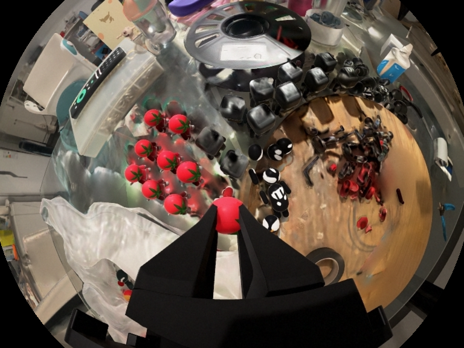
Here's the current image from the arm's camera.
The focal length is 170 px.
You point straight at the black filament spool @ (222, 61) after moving 6 millimetres left and 115 millimetres up.
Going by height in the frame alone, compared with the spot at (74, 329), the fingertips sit higher.
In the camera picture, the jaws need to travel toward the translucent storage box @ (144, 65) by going up.
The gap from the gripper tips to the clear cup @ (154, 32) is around 372 millimetres.
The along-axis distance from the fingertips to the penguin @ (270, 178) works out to 66 millimetres.
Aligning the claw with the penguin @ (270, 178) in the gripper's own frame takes 47 millimetres right and 16 millimetres down.
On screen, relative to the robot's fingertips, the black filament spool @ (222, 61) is higher.
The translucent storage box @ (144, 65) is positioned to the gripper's left.
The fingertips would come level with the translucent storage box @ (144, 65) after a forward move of 199 millimetres.
